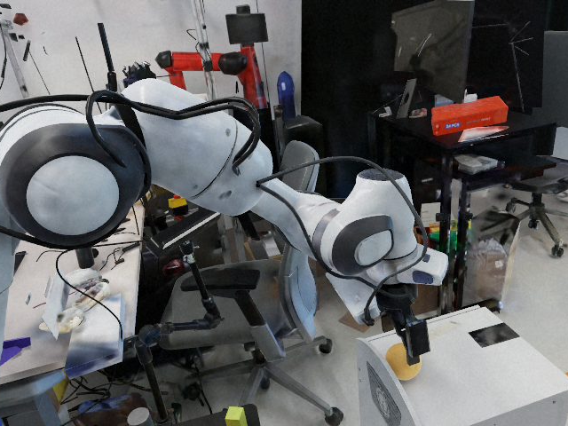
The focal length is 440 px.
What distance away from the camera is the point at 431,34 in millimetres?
1951

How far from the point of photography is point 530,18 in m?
1.94

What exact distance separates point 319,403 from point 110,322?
0.97m

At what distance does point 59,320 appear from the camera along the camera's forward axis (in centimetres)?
102.2

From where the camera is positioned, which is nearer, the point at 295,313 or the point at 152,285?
the point at 295,313

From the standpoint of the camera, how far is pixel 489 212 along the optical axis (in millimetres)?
2296

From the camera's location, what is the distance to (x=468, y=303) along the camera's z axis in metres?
2.26

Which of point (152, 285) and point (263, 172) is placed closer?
point (263, 172)

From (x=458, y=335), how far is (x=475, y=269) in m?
1.50

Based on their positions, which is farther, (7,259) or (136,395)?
(136,395)

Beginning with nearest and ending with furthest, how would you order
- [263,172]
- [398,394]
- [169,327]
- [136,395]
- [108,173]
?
[108,173] → [263,172] → [398,394] → [169,327] → [136,395]

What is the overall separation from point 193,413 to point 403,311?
1.42 meters

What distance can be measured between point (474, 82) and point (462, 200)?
65.0 cm

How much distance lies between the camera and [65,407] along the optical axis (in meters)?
1.38

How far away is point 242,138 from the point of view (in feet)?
1.58

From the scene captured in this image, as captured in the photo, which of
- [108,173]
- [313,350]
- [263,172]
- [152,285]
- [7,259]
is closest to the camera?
[108,173]

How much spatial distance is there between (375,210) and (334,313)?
69.47 inches

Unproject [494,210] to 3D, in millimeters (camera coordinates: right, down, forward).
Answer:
(1106, -11, 2307)

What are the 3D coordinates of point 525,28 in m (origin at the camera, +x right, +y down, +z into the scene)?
(1.079, -0.821, 1.960)

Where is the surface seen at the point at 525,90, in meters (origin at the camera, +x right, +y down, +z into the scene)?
(1.146, -0.578, 2.082)

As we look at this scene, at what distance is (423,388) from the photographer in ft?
2.63

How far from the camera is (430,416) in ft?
2.45

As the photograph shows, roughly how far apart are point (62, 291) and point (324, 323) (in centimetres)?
142.0
